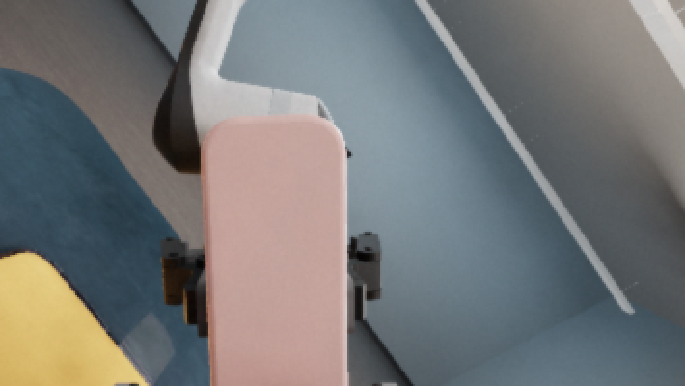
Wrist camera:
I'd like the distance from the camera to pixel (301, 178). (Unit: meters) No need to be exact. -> 0.14 meters
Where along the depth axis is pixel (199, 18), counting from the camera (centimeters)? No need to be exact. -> 35 centimeters
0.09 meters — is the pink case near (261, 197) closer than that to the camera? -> no
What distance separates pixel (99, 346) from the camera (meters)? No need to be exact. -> 0.30 meters
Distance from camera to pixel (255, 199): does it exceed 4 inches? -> yes
